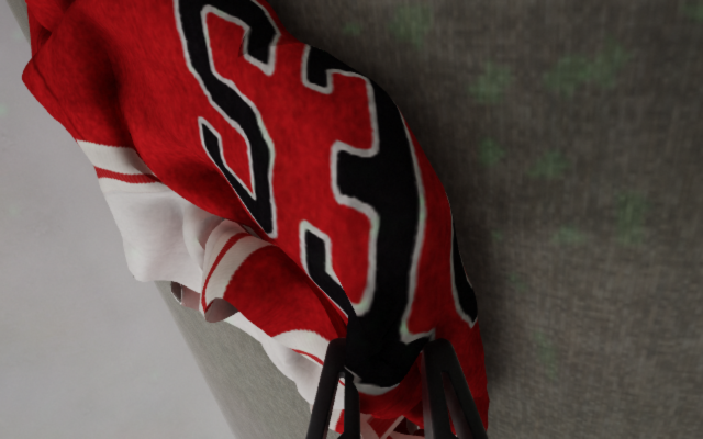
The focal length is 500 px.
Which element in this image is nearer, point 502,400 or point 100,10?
point 100,10

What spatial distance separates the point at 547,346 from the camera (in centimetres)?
14.8

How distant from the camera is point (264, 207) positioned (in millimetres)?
119

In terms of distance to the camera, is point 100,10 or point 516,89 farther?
point 100,10

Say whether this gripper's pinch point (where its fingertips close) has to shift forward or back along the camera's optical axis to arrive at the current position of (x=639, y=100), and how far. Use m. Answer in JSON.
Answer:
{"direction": "back", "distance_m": 0.018}

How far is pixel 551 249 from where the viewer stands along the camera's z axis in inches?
5.03

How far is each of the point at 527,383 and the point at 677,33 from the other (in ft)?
0.368

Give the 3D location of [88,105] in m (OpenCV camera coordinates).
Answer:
(-0.080, -0.034, 0.153)

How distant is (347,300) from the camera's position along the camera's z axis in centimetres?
11.0

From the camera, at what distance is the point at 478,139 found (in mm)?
121

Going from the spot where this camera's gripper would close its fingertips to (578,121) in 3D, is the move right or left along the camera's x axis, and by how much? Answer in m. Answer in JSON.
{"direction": "right", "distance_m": 0.040}

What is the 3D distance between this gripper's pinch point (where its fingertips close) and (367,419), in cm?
5.5

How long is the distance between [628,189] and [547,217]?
1.9cm

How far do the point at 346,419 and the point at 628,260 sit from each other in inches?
3.01

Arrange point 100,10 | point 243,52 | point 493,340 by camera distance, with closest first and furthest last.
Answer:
point 243,52, point 100,10, point 493,340

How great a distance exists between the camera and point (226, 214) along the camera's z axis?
0.497 ft

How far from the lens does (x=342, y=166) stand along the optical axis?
0.106 meters

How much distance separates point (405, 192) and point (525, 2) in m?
0.044

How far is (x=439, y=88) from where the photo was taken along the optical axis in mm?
119

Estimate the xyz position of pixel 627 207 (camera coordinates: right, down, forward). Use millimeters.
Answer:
(62, -3, 112)

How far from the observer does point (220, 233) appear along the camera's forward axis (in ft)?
0.494

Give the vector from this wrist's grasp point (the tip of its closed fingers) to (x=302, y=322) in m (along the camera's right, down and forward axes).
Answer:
(-0.021, -0.003, 0.016)

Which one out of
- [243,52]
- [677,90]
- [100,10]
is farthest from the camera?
[100,10]

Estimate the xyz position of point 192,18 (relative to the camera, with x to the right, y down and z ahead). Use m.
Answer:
(-0.038, -0.049, 0.121)

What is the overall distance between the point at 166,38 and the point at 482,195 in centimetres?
8.9
